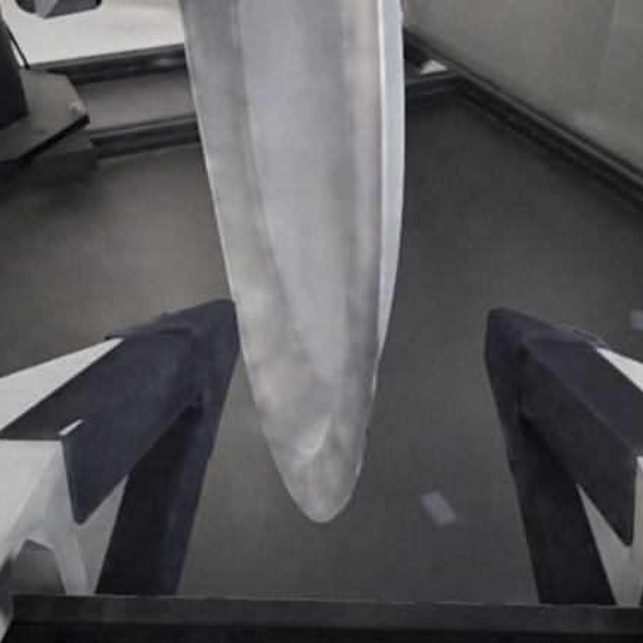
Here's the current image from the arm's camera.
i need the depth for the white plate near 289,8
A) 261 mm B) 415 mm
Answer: A
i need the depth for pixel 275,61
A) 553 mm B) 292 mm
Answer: B
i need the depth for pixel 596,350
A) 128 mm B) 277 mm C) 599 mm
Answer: A
